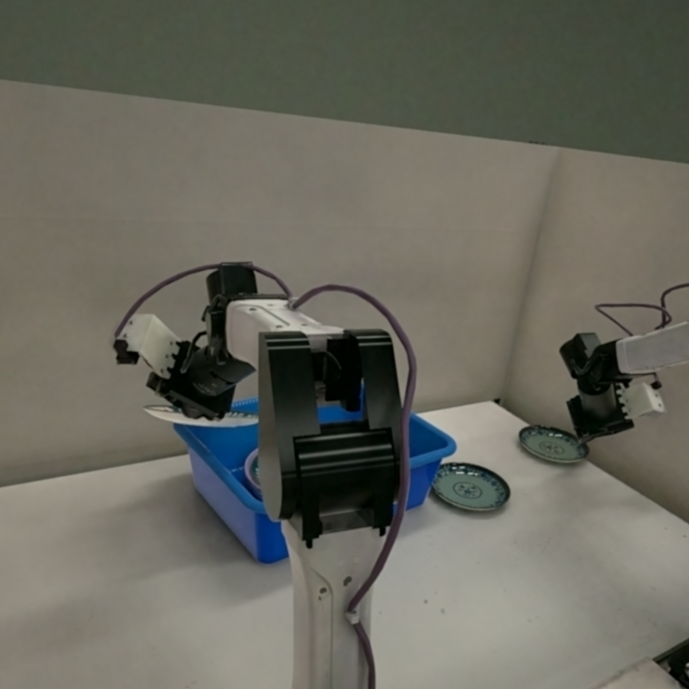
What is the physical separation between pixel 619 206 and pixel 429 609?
87.5 centimetres

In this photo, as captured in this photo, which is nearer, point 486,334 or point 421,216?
point 421,216

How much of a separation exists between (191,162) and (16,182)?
25.0cm

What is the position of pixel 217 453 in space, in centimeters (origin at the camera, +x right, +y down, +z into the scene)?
(-22.1, 19.0, 105.9)

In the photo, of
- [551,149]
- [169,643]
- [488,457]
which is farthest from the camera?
[551,149]

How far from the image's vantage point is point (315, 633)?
1.324 feet

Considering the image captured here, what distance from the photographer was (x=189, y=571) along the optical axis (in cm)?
84.3

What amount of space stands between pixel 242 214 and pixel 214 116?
0.16 meters

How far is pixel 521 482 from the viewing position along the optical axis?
3.782 ft

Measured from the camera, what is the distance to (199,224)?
1029 mm

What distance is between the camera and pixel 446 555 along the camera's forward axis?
926 millimetres

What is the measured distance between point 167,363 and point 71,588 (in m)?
0.34

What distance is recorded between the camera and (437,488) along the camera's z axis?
1.09m

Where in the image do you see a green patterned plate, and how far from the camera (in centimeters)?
(542, 446), 129.2 centimeters

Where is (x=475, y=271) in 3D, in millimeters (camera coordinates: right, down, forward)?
(292, -162, 1354)

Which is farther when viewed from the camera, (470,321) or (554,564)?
(470,321)

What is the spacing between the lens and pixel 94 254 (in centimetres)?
96.7

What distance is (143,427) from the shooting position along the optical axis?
1108mm
